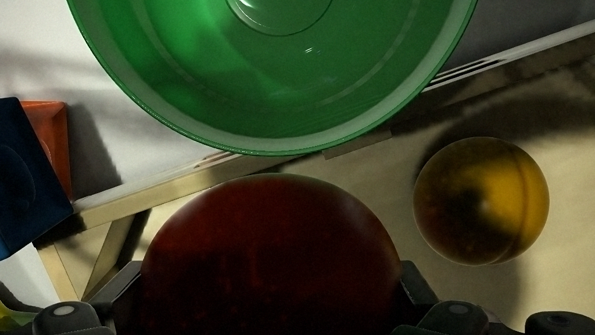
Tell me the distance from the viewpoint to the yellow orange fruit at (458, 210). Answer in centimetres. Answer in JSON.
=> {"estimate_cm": 22.8}
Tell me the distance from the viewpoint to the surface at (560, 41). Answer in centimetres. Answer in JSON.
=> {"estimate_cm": 22.7}
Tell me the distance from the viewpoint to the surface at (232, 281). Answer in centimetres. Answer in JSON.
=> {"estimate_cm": 11.8}
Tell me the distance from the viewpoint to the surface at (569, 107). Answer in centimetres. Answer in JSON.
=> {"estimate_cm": 27.3}
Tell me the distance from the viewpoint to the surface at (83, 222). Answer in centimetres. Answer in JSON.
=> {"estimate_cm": 23.4}
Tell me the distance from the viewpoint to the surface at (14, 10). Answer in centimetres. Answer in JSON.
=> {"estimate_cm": 27.1}
